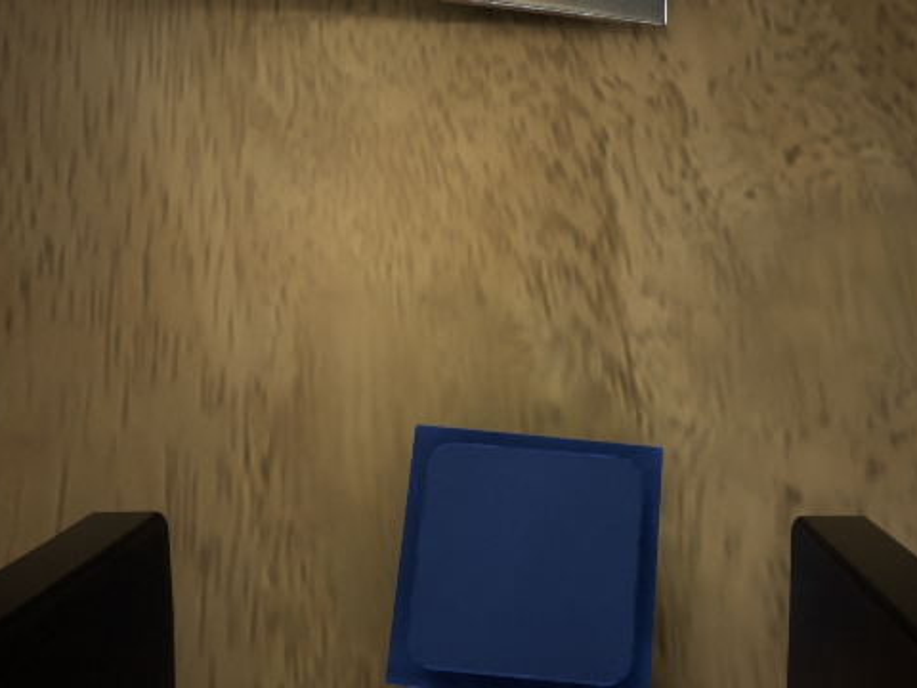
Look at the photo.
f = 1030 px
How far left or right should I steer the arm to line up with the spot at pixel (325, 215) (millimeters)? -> Left by 31 mm
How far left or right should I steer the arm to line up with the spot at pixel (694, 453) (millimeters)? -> Right by 32 mm
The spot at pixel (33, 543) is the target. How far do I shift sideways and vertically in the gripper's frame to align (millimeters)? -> Left by 76 mm, then down by 10 mm
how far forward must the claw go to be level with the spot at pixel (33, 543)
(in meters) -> 0.058 m
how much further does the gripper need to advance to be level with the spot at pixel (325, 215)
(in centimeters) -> 7.8 cm
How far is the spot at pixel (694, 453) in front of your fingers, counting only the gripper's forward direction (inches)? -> 2.4 in
